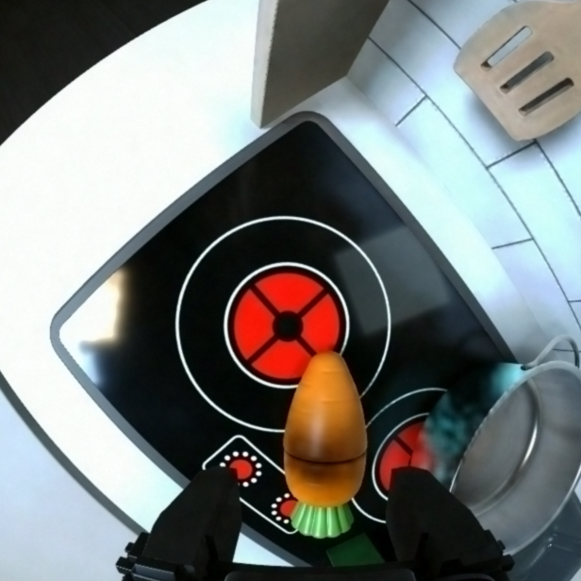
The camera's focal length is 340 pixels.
Let me know the depth of the toy carrot at pixel x=314, y=421. I need it in cm.
Around 13 centimetres

Give the depth of the metal pot at pixel x=509, y=456 relative to the camera. I need it in cm.
Around 18 centimetres

For this photo, is point x=125, y=542 or point x=427, y=95 closer to the camera?
Point x=427, y=95

Determine whether point x=556, y=409 is located at a distance greater than 26 centimetres from the camera. (Y/N)
N

distance from camera to point x=524, y=519 in cm?
Around 15 centimetres

